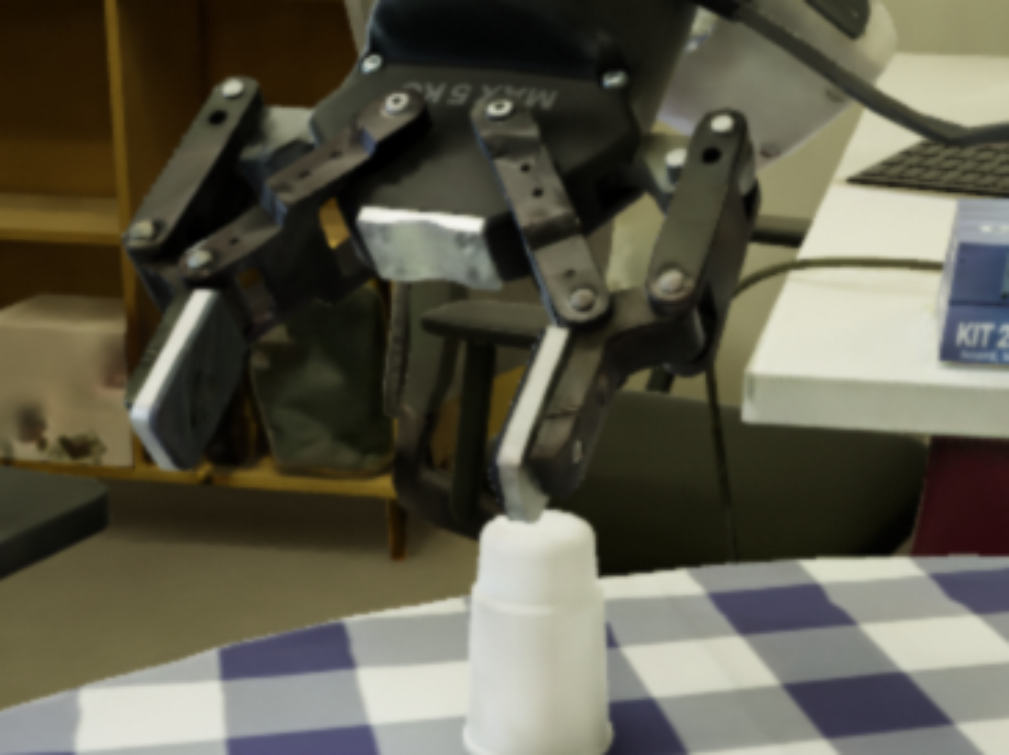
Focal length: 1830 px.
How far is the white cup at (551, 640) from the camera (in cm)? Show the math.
True size ≈ 4.0 cm
Edges: (469, 640), (606, 640)
Apparent size = 606 − 469 = 137 px
Depth = focal length × true size / apparent size = 1830 × 4.0 / 137 = 53.4 cm
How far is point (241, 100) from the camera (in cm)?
44.6
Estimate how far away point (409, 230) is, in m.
0.41
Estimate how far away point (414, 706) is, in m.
0.57
